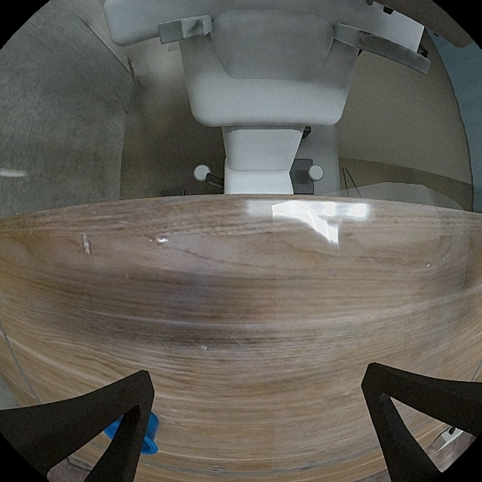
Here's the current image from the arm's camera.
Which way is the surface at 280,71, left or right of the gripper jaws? right
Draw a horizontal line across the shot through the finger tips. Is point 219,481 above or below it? below
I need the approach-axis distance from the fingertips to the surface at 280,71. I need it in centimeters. 23.9 cm
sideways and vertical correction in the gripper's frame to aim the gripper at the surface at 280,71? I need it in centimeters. right: 5.6 cm / up: 30.7 cm
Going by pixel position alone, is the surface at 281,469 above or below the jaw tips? below
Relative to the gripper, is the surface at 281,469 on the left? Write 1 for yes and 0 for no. 0
